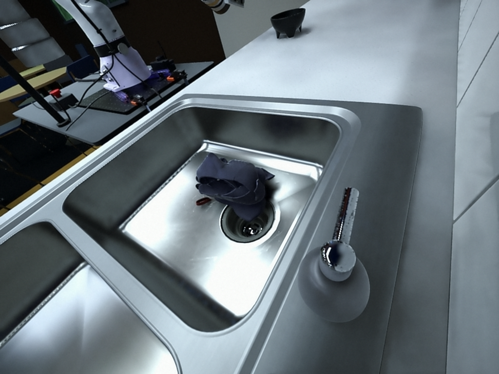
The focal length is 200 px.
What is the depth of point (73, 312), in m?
0.350
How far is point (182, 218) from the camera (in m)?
0.437
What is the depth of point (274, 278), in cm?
19.6
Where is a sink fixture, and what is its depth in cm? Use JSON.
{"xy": [342, 261], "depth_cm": 12.2}
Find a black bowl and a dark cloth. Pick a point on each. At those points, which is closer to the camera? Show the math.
Black bowl: at (291, 18), depth ~ 66.4 cm
Dark cloth: at (244, 180), depth ~ 35.1 cm
Depths: 35.1 < 66.4
Closer: dark cloth
